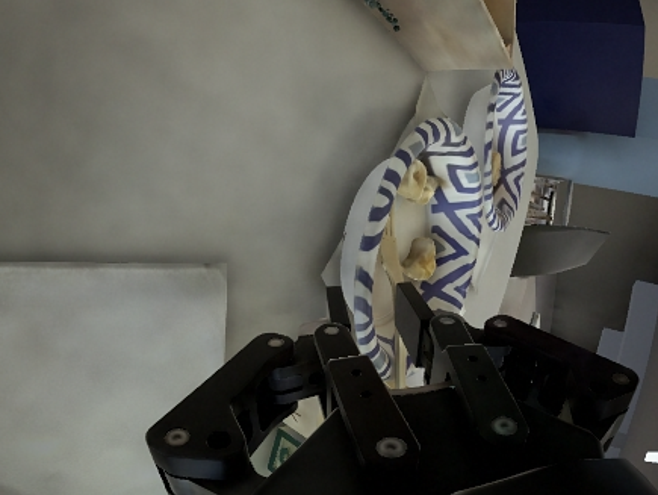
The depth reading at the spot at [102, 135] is 97mm.
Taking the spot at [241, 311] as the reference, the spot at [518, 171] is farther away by 202mm.
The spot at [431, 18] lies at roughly 170mm from the camera.
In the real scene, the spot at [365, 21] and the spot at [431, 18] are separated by 36mm, point to point.
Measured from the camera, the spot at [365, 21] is 177mm away.
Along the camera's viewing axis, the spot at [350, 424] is 77mm out.
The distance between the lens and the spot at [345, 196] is 193mm.
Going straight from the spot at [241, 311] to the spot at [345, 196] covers 79mm.
